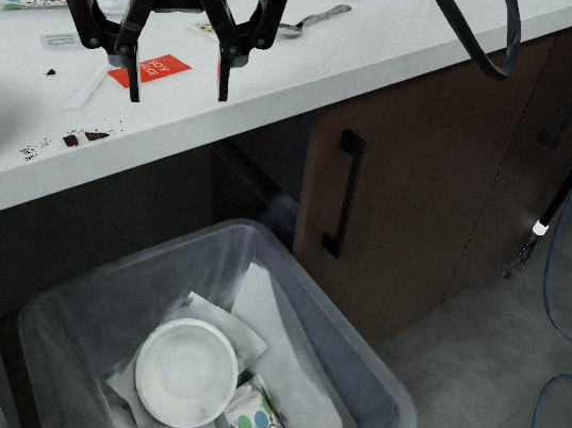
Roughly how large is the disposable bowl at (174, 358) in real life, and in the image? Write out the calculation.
Physical size ≈ 15.4 cm
Opposite edges: (149, 411), (224, 335)
Apparent size = √((224 - 149)² + (411 - 335)²) = 107 px
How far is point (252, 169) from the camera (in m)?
0.951
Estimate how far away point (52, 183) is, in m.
0.466
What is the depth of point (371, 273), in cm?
95.3
